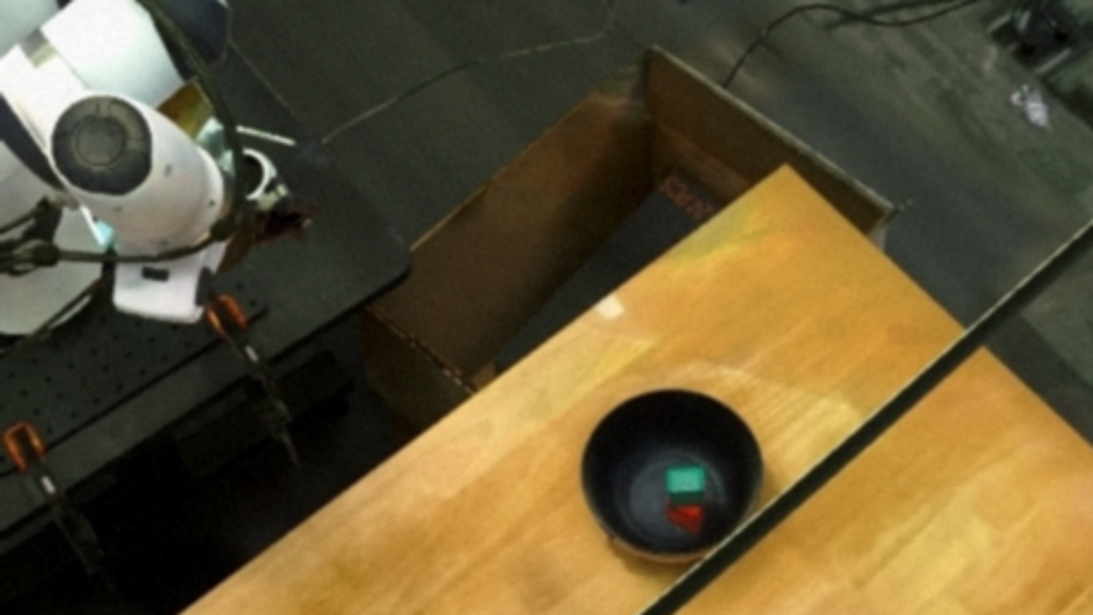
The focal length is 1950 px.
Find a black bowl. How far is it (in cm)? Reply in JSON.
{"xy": [643, 457], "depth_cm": 189.0}
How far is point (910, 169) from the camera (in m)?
2.957
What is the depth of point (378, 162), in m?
2.930
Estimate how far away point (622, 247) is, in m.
2.704
